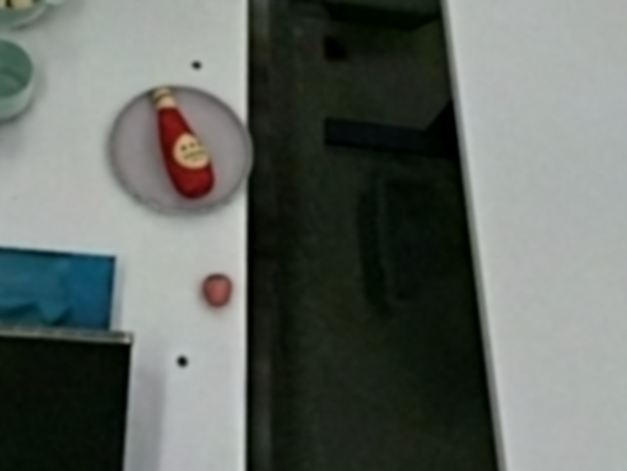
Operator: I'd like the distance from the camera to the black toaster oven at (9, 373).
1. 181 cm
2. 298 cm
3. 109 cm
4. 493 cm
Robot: 3
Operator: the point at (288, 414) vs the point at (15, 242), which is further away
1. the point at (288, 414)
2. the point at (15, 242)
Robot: 1
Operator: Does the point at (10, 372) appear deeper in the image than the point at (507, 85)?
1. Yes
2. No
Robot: 2
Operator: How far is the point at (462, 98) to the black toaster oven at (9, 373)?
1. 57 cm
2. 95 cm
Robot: 2
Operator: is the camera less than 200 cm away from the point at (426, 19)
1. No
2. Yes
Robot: 1
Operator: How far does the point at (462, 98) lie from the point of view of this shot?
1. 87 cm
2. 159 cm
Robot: 2
